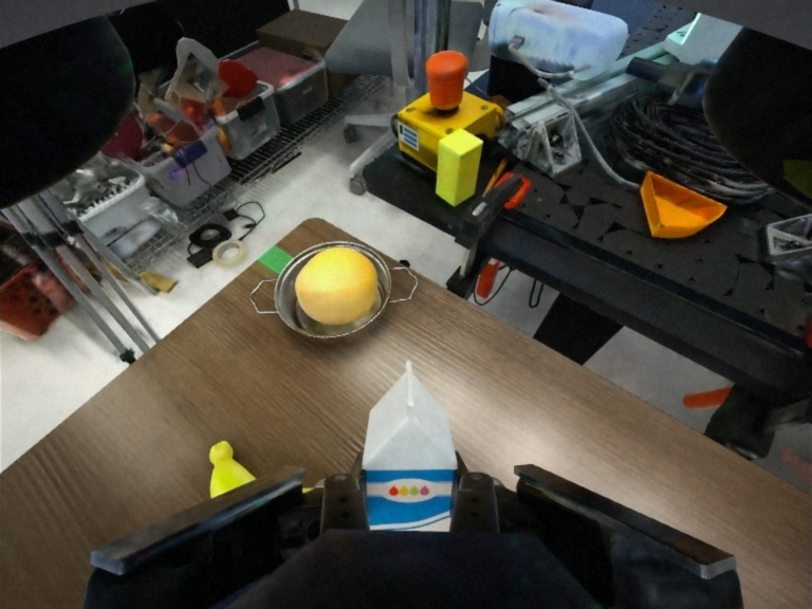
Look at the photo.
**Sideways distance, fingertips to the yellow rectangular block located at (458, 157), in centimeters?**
Right by 5cm.

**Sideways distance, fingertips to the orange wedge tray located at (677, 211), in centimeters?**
Right by 25cm.

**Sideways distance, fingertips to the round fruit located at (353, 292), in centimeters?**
Left by 4cm.

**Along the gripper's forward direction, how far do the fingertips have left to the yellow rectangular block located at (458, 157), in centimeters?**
11cm.

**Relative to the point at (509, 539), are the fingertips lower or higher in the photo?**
Higher.

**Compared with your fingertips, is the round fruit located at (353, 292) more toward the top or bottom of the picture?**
Top.

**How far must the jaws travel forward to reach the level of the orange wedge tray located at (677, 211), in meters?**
0.13m.

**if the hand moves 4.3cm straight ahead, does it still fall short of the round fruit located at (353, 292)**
Yes.

